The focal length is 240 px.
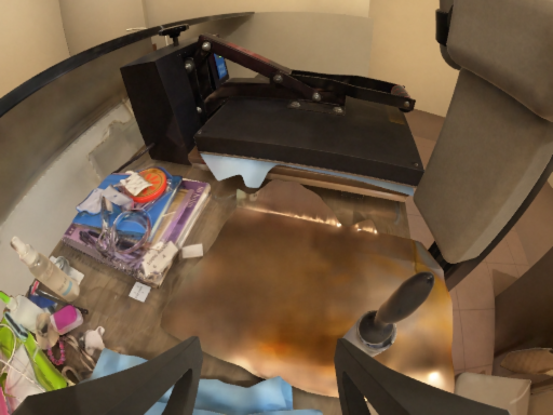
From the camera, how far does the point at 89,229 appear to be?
35.5 centimetres

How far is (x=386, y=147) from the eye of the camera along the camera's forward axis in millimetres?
348

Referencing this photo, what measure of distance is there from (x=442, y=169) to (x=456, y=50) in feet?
0.618

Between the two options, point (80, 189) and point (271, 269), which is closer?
point (271, 269)

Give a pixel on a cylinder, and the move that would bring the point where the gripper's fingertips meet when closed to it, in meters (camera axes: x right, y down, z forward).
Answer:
(406, 298), offset (0.080, -0.008, 0.030)

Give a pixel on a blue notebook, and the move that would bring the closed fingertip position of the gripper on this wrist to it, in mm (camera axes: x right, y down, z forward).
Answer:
(129, 227), offset (-229, -30, 242)

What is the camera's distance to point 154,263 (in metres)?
0.316

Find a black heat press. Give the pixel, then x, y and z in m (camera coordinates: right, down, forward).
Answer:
[339,120], at (0.112, -0.155, 0.403)

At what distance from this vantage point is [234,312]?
0.289 metres

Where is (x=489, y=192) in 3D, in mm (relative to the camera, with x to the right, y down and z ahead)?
(275, -19, 227)

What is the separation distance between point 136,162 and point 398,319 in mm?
630

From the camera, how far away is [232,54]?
1.345 ft

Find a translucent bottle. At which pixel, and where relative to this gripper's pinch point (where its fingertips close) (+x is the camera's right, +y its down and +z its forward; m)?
(55,276), offset (-0.329, 0.042, 0.156)

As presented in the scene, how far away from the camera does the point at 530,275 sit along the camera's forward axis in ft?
2.201

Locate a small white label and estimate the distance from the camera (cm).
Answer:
(189, 249), 36.7 cm

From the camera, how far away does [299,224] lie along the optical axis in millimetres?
399

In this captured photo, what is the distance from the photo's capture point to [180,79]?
0.413 metres

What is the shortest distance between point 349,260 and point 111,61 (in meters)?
0.980

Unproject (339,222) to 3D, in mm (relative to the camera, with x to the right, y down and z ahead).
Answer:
(108, 25, 406)

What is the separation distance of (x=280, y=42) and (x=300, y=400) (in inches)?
77.70

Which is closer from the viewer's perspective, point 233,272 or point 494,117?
point 494,117

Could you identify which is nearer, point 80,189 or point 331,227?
point 331,227
